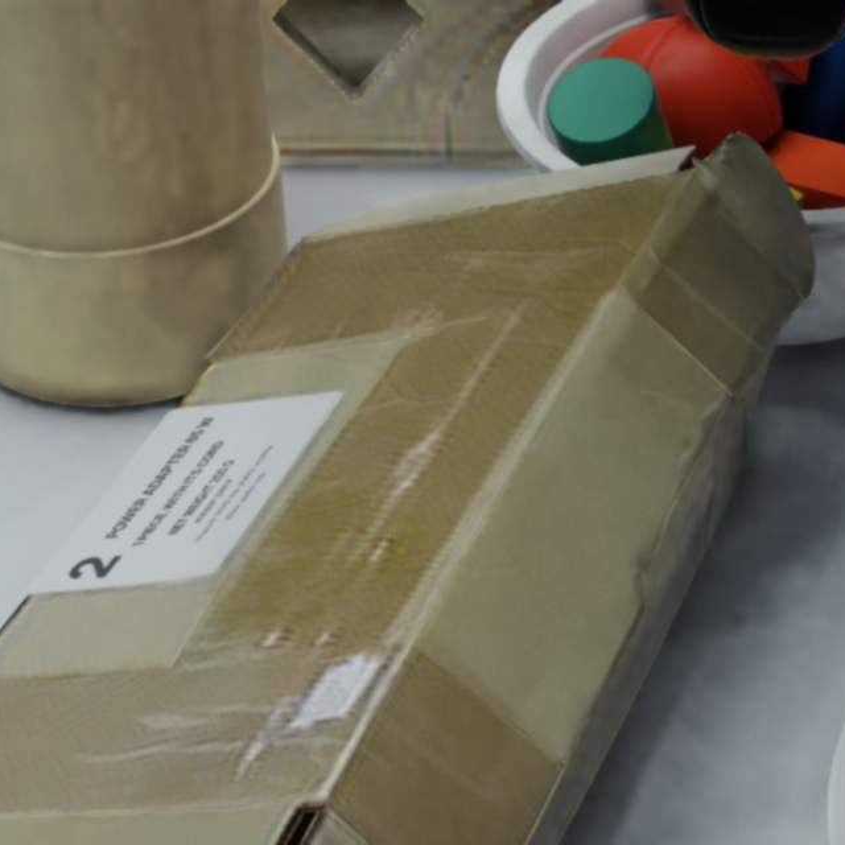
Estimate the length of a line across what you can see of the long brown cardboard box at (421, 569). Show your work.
True size: about 13.8 cm
Edges: (190, 388), (620, 725)
Apparent size = sqrt((620 - 190)^2 + (725 - 388)^2) = 546 px
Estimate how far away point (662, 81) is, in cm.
99.4
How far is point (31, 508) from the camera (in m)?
0.93
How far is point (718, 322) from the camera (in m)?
0.86
